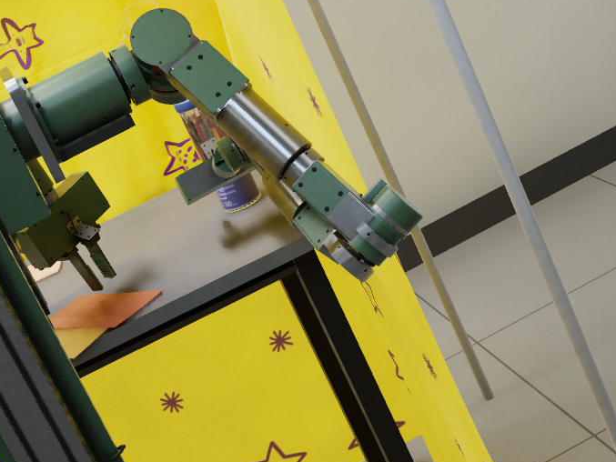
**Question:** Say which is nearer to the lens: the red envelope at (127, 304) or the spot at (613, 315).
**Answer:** red envelope at (127, 304)

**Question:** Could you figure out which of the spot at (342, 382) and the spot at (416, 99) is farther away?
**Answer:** spot at (416, 99)

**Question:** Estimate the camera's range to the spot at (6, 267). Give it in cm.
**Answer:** 182

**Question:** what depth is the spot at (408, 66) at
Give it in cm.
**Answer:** 384

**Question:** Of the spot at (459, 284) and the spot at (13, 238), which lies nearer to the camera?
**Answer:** spot at (13, 238)

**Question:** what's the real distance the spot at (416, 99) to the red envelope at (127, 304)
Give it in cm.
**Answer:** 175

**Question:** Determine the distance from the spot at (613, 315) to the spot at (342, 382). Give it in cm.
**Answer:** 71

